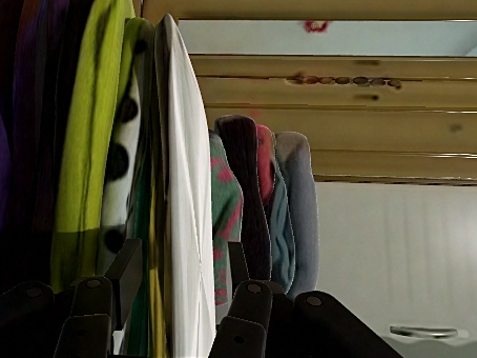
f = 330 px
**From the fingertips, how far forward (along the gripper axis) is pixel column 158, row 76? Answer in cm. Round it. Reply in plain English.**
Only counting the approach direction, pixel column 158, row 76 is forward of the fingertip plane by 5cm.

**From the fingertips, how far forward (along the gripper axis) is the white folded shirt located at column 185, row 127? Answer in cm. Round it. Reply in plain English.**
Only counting the approach direction, the white folded shirt located at column 185, row 127 is forward of the fingertip plane by 8cm.

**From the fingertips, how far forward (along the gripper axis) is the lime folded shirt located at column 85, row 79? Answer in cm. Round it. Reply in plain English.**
Only counting the approach direction, the lime folded shirt located at column 85, row 79 is forward of the fingertip plane by 3cm.

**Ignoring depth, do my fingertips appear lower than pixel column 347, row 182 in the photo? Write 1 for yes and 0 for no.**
1.

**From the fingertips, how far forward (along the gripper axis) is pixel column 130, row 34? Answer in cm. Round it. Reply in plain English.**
Only counting the approach direction, pixel column 130, row 34 is forward of the fingertip plane by 6cm.

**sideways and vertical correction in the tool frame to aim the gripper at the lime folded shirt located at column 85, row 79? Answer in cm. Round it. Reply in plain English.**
The sideways and vertical offset from the gripper's axis to the lime folded shirt located at column 85, row 79 is 6cm to the left and 9cm up.

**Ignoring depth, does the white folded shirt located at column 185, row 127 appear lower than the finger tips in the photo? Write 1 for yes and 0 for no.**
0.

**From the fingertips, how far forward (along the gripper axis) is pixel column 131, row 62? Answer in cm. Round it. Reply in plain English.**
Only counting the approach direction, pixel column 131, row 62 is forward of the fingertip plane by 6cm.

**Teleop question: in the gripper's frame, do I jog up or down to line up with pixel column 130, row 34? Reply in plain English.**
To aim directly at pixel column 130, row 34, the end effector must shift, in its own frame, up.

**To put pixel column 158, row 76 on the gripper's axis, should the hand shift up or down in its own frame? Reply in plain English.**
To aim directly at pixel column 158, row 76, the end effector must shift, in its own frame, up.

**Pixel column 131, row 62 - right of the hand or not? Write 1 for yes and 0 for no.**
0

